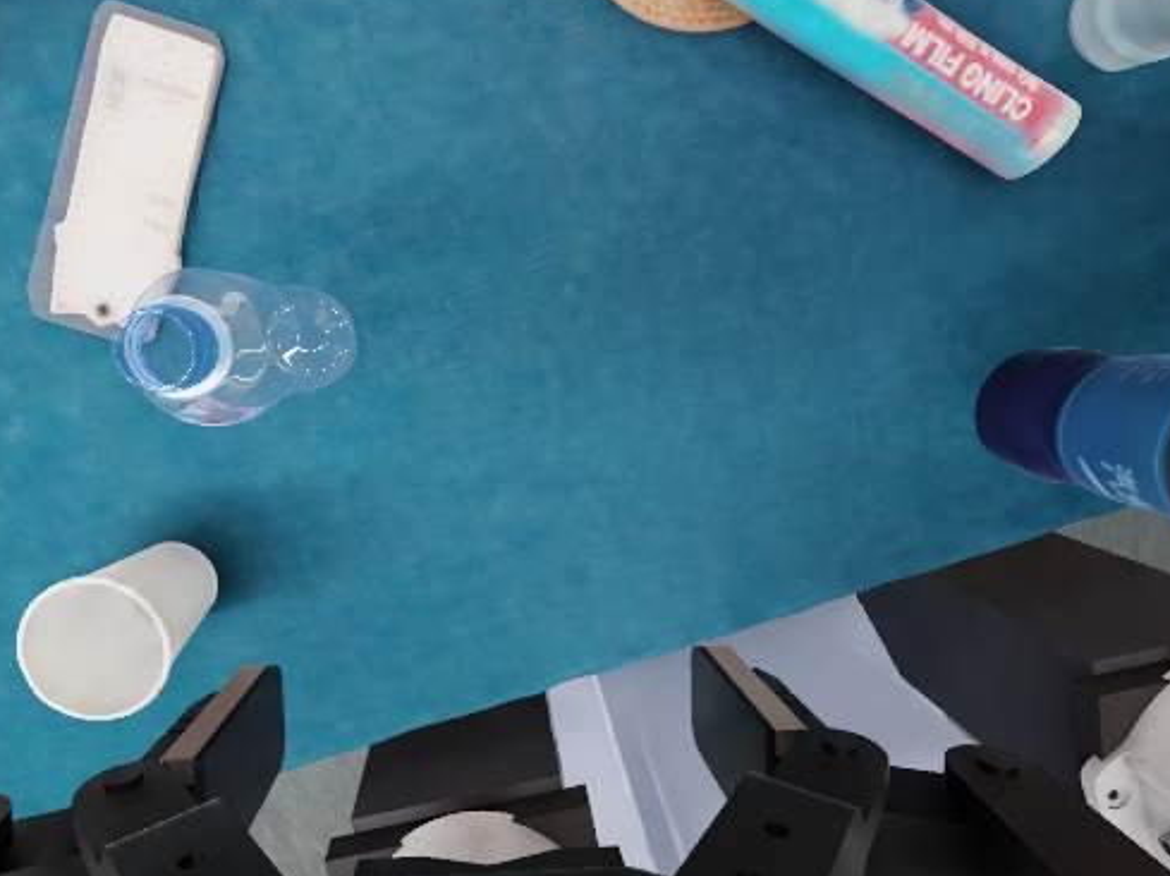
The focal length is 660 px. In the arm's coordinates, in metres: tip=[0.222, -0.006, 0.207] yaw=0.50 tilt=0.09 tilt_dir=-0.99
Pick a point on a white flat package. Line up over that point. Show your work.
White flat package: pixel (108, 166)
Where the gripper would land: (482, 457)
Error right in the picture ≈ -0.197 m
Error up in the picture ≈ 0.168 m
Picture right, in the arm's axes = (cos(yaw), sin(yaw)) = (cos(0.50), sin(0.50)) = (0.878, 0.479)
Picture up, in the arm's axes = (-sin(yaw), cos(yaw)) = (-0.479, 0.878)
Move = error right × picture right + error up × picture up = -0.197 × (0.878, 0.479) + 0.168 × (-0.479, 0.878) = (-0.253, 0.053) m
Goal = tip + move = (0.222, -0.006) + (-0.253, 0.053) = (-0.031, 0.047) m
Length of the move = √((-0.253)² + 0.053²) = 0.258 m
Lined up before the move (within 0.02 m)? 0.258 ≥ 0.02, so no
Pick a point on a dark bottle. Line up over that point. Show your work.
Dark bottle: pixel (1147, 458)
Where the gripper would land: (482, 457)
Error right in the picture ≈ 0.240 m
Error up in the picture ≈ 0.025 m
Picture right, in the arm's axes = (cos(yaw), sin(yaw)) = (cos(0.50), sin(0.50)) = (0.878, 0.479)
Picture up, in the arm's axes = (-sin(yaw), cos(yaw)) = (-0.479, 0.878)
Move = error right × picture right + error up × picture up = 0.240 × (0.878, 0.479) + 0.025 × (-0.479, 0.878) = (0.199, 0.137) m
Goal = tip + move = (0.222, -0.006) + (0.199, 0.137) = (0.421, 0.131) m
Length of the move = √(0.199² + 0.137²) = 0.242 m
Lined up before the move (within 0.02 m)? 0.242 ≥ 0.02, so no
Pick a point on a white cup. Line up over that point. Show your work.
White cup: pixel (166, 592)
Where the gripper would land: (482, 457)
Error right in the picture ≈ -0.163 m
Error up in the picture ≈ -0.053 m
Picture right, in the arm's axes = (cos(yaw), sin(yaw)) = (cos(0.50), sin(0.50)) = (0.878, 0.479)
Picture up, in the arm's axes = (-sin(yaw), cos(yaw)) = (-0.479, 0.878)
Move = error right × picture right + error up × picture up = -0.163 × (0.878, 0.479) + (-0.053) × (-0.479, 0.878) = (-0.118, -0.125) m
Goal = tip + move = (0.222, -0.006) + (-0.118, -0.125) = (0.104, -0.131) m
Length of the move = √((-0.118)² + (-0.125)²) = 0.172 m
Lined up before the move (within 0.02 m)? 0.172 ≥ 0.02, so no
